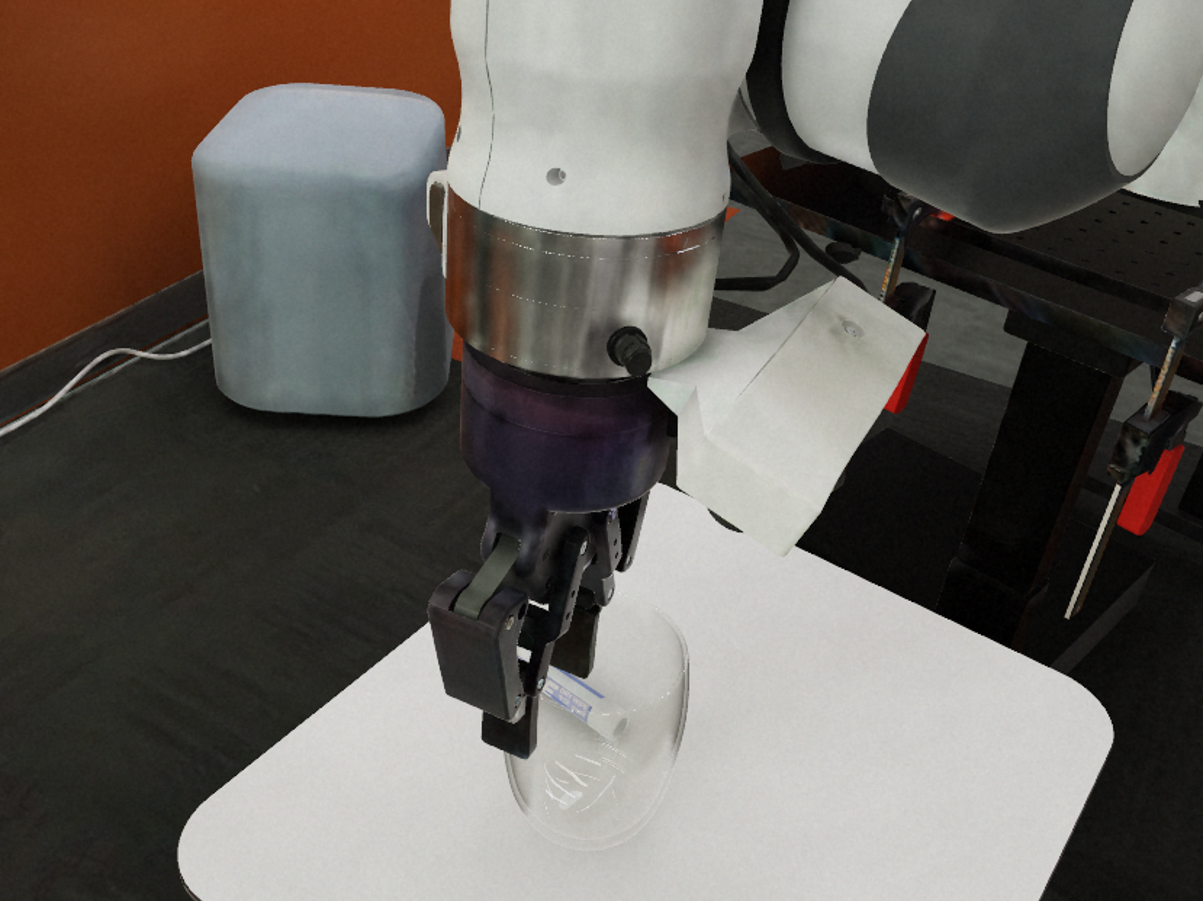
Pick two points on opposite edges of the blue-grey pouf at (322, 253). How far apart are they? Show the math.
Real size ~ 56.9 cm
Edge pixels: (316, 84), (329, 414)
Apparent size = sqrt((329 - 316)**2 + (414 - 84)**2) = 330 px
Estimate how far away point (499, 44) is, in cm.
30.8
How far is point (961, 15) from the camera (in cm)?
29.6
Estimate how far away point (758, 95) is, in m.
0.356
